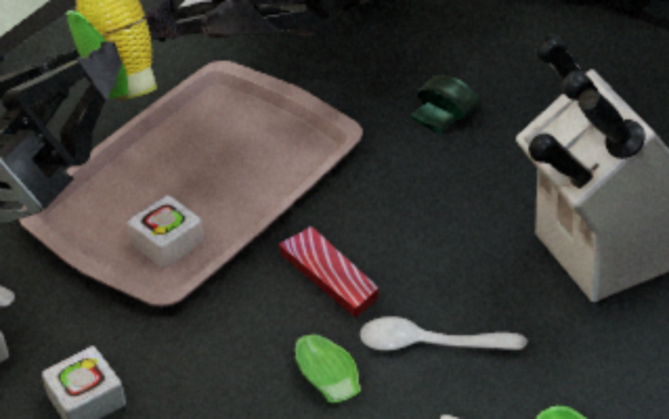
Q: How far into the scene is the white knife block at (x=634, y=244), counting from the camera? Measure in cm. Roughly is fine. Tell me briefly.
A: 95 cm or so.
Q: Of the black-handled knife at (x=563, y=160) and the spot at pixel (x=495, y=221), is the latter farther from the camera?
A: yes
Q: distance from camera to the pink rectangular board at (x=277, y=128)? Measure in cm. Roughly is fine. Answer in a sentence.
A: Its depth is about 111 cm.
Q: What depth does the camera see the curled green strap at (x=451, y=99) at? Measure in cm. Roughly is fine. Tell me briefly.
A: Close to 109 cm.
